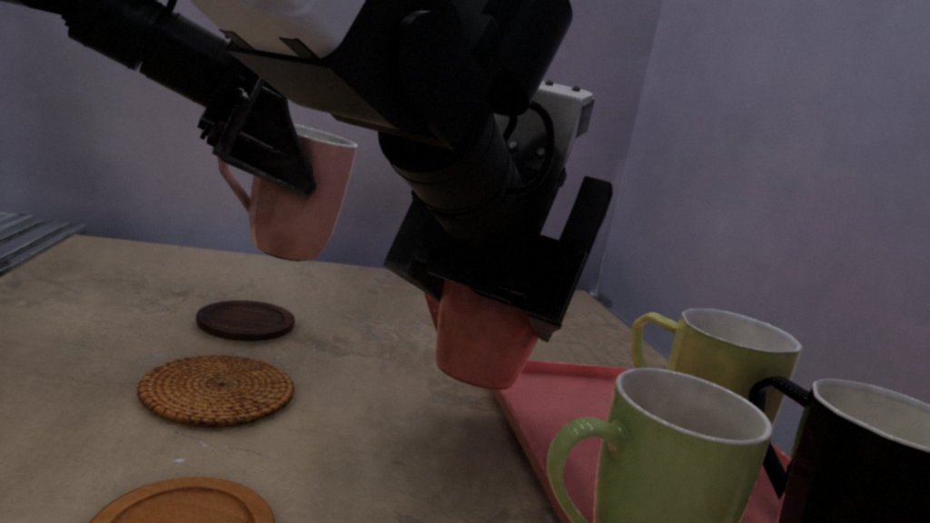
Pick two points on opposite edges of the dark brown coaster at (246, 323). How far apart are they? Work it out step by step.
Physical size ≈ 9.0 cm
Edges: (196, 320), (295, 320)
Size in the image = 295 − 196 = 99 px
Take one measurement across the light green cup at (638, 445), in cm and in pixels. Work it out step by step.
Physical size ≈ 10.6 cm
Edges: (550, 445), (768, 445)
Size in the image = 768 − 550 = 218 px
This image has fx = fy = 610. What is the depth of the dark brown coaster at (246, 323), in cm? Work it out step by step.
Depth = focal length × physical size / size in the image = 610 × 9.0 / 99 = 55.5 cm
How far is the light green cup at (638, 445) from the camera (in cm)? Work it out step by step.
Depth = focal length × physical size / size in the image = 610 × 10.6 / 218 = 29.7 cm
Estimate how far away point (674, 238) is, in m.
0.79
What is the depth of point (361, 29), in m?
0.22
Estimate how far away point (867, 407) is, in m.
0.38
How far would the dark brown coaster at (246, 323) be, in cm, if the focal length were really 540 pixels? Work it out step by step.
Depth = focal length × physical size / size in the image = 540 × 9.0 / 99 = 49.1 cm
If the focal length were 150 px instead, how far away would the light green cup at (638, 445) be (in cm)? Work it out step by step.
Depth = focal length × physical size / size in the image = 150 × 10.6 / 218 = 7.3 cm
